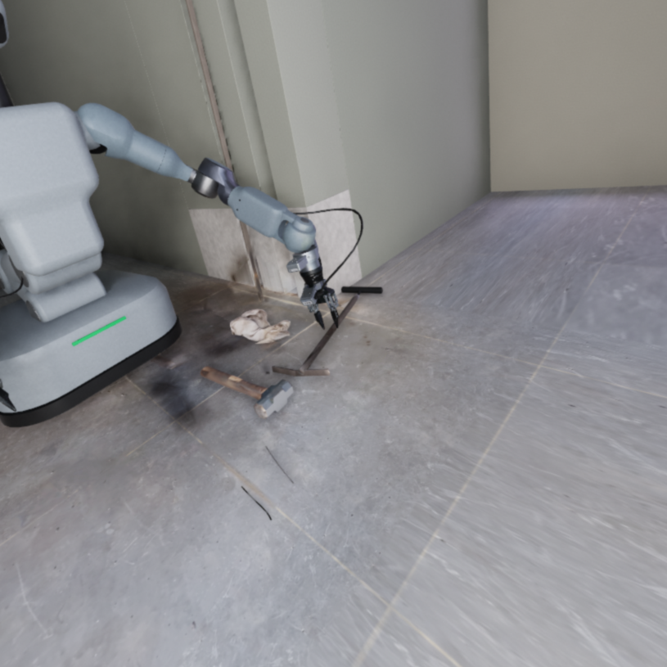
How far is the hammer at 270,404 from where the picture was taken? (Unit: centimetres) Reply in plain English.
From the look of it, the hammer at 270,404 is 91 cm from the camera.

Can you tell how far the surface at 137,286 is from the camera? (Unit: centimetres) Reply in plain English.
The range from the camera to the surface at 137,286 is 112 cm.

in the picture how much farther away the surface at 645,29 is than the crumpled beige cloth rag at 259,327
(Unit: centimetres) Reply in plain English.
Relative to the crumpled beige cloth rag at 259,327, the surface at 645,29 is further back by 42 cm.

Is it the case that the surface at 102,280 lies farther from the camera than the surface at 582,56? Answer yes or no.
no

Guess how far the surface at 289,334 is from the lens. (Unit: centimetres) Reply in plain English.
Along the camera's viewing axis, the surface at 289,334 is 124 cm out.

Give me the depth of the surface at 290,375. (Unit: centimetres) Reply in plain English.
The scene depth at the surface at 290,375 is 105 cm.

